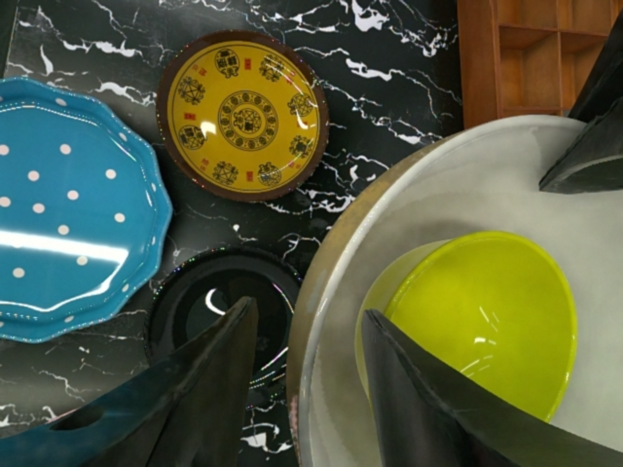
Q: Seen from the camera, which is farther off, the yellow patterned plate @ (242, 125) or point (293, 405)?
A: The yellow patterned plate @ (242, 125)
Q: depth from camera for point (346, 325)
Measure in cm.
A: 18.6 cm
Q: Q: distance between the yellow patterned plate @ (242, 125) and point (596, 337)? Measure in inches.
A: 11.8 in
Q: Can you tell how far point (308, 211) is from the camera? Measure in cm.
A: 34.5 cm
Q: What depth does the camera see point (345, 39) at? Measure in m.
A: 0.350 m
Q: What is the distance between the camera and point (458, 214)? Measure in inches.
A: 7.6 in
